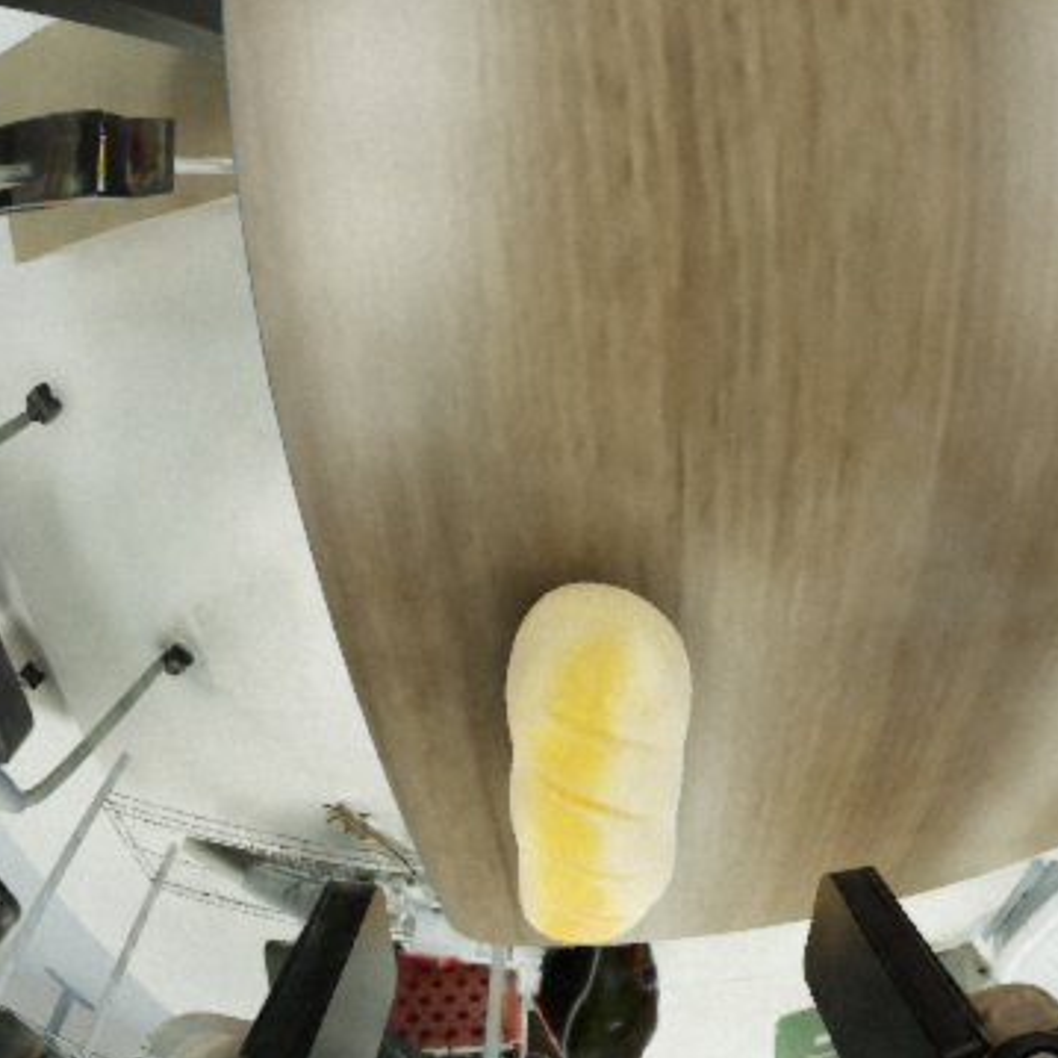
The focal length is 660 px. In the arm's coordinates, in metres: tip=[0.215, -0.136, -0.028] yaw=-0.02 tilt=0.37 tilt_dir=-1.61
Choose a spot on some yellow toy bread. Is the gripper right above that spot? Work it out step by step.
Yellow toy bread: at (567, 791)
Going straight down, the gripper lands at: (598, 819)
Offset right in the picture ≈ -0.005 m
Offset up in the picture ≈ 0.006 m
Picture right, in the arm's axes = (cos(yaw), sin(yaw)) = (cos(-0.02), sin(-0.02)) = (1.000, -0.020)
Picture up, in the arm's axes = (-sin(yaw), cos(yaw)) = (0.020, 1.000)
Move = offset right * picture right + offset up * picture up = -0.005 * (1.000, -0.020) + 0.006 * (0.020, 1.000) = (-0.005, 0.006) m
Goal = tip + move = (0.215, -0.136) + (-0.005, 0.006) = (0.210, -0.130) m
Length of the move = sqrt((-0.005)^2 + 0.006^2) = 0.008 m
Lined up (within 0.02 m)? 0.008 < 0.02, so yes
